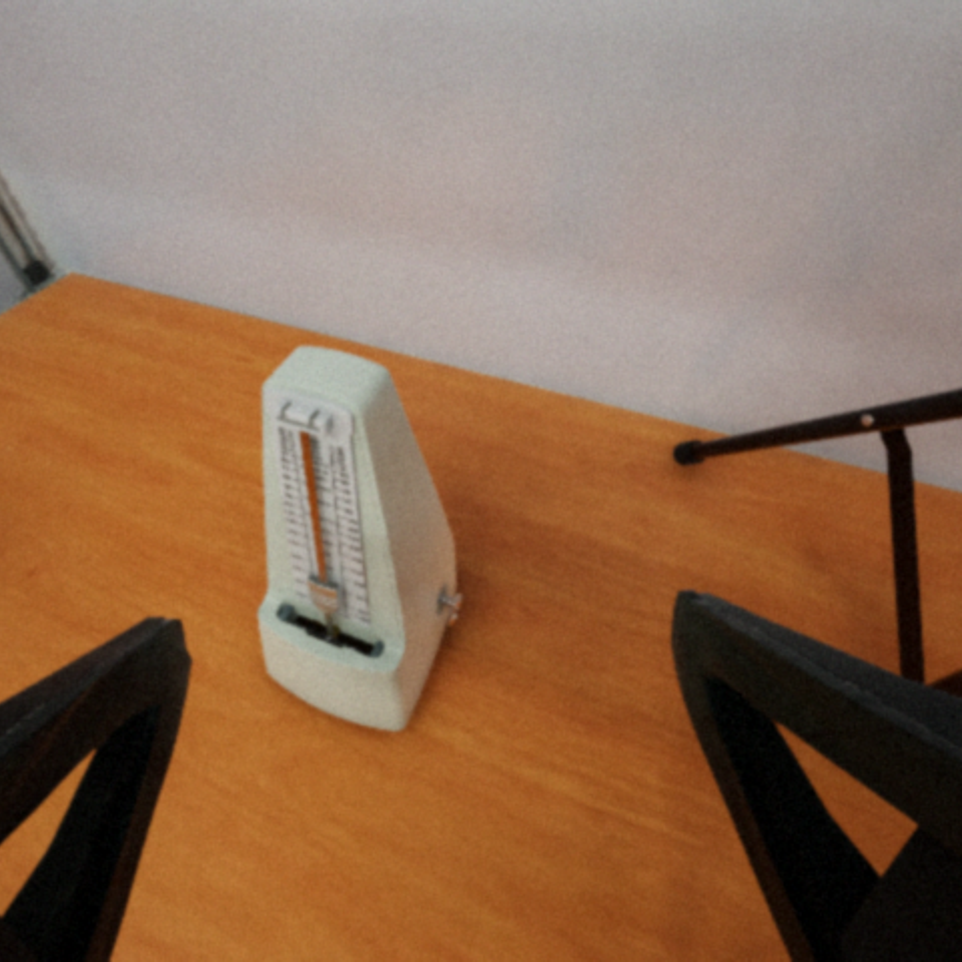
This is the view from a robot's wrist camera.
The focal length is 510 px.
**how far left or right do the fingers have to go to be in line with the white metronome at 331,628**
left 1.6 inches

**From the tips of the fingers, how far forward along the approach axis is the white metronome at 331,628?**
4.6 inches

**Operator question: how far should I jog the arm left/right and up/down to center on the spot at pixel 914,331?**
right 13.0 inches, up 0.0 inches

